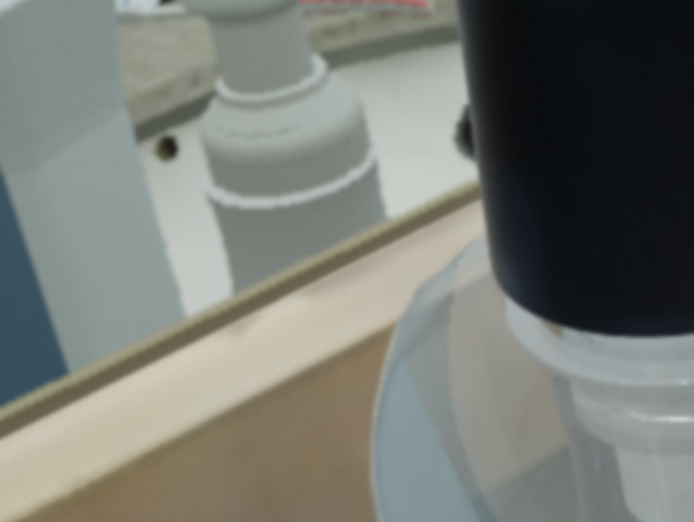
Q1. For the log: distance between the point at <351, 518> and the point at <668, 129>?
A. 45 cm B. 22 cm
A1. B

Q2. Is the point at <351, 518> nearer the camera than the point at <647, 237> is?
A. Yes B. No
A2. B

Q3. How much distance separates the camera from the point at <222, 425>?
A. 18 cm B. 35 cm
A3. B

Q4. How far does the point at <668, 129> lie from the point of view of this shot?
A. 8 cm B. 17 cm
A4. B

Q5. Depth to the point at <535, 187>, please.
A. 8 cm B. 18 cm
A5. B

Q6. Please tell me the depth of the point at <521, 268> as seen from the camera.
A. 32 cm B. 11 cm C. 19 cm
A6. C

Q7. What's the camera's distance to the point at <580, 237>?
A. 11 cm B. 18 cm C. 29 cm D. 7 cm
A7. B

